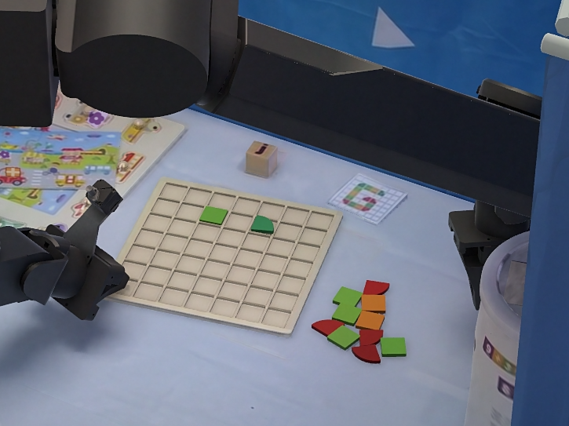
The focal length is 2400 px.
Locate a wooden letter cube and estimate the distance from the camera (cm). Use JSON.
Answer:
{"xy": [256, 153], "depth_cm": 277.5}

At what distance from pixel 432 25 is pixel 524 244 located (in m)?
0.38

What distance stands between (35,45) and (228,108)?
0.578 ft

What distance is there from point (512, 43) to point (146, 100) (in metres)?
0.71

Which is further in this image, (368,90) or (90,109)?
(90,109)

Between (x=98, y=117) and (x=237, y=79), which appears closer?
(x=237, y=79)

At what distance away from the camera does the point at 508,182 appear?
6.923 feet

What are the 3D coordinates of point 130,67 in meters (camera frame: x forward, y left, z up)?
(1.975, 0.126, 0.120)

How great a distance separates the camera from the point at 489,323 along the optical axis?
2.31 meters

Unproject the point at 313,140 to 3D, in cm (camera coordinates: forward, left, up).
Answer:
(205.4, -2.5, 6.2)

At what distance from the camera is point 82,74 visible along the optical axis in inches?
78.20

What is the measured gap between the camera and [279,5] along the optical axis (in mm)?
2718

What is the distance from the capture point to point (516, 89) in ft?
6.94

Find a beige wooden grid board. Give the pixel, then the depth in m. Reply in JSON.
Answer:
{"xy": [177, 276], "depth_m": 2.641}

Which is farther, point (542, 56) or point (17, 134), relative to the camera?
point (17, 134)

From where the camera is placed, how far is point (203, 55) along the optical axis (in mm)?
1975

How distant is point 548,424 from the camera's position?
171.6 cm

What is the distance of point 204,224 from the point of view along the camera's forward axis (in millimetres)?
2710

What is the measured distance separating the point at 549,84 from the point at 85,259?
3.814 feet
